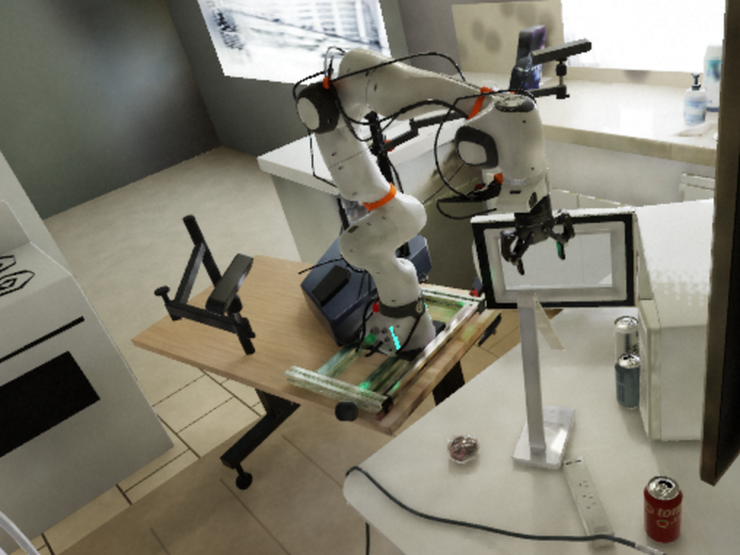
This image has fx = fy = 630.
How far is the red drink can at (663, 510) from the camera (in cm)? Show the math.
Real span ≈ 12.6 cm
Edges: (663, 475), (663, 542)
Apparent span = 542 - 475 = 67 px
Depth = focal length × real span / apparent span = 630 × 12.6 / 67 = 118.5 cm
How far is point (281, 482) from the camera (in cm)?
253.7
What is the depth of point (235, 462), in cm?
242.4
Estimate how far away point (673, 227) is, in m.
1.465
